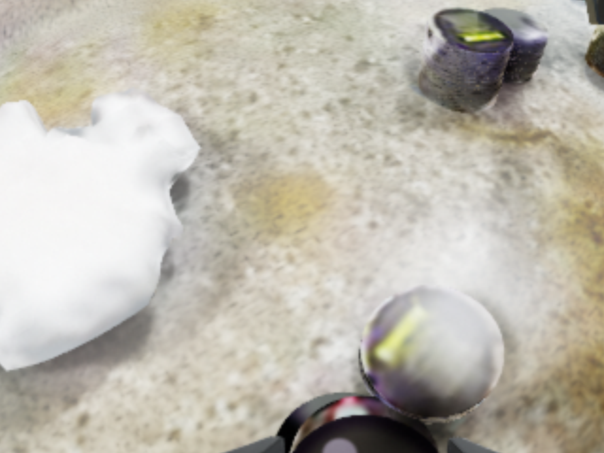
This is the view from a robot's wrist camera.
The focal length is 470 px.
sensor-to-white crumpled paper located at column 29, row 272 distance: 4.6 inches
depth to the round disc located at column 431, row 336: 5.0 inches
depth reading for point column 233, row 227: 6.4 inches
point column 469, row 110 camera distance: 7.6 inches
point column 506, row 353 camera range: 5.1 inches
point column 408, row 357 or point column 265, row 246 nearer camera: point column 408, row 357
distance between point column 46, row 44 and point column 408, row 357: 10.6 inches
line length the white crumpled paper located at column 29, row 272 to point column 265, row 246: 3.0 inches
